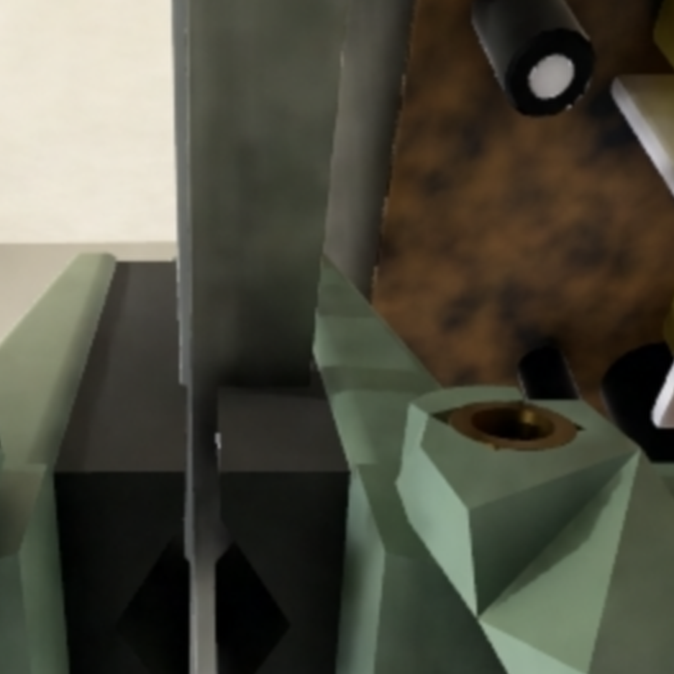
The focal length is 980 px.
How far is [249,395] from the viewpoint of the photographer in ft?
0.219

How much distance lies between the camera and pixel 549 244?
0.157m

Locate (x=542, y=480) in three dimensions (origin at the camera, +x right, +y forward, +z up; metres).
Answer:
(0.009, 0.043, -0.006)

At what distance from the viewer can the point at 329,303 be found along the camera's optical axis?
0.085 m

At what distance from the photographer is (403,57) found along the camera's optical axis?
143mm

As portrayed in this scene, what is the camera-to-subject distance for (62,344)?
2.83 inches

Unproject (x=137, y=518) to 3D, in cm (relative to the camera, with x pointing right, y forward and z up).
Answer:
(-1.2, 5.5, -1.1)

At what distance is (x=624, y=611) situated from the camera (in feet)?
0.112

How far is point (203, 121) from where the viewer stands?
0.057m

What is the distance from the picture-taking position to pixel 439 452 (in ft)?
0.149

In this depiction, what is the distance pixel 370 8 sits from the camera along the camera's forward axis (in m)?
0.139

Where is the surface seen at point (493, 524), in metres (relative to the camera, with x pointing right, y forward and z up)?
(0.006, 0.041, -0.008)
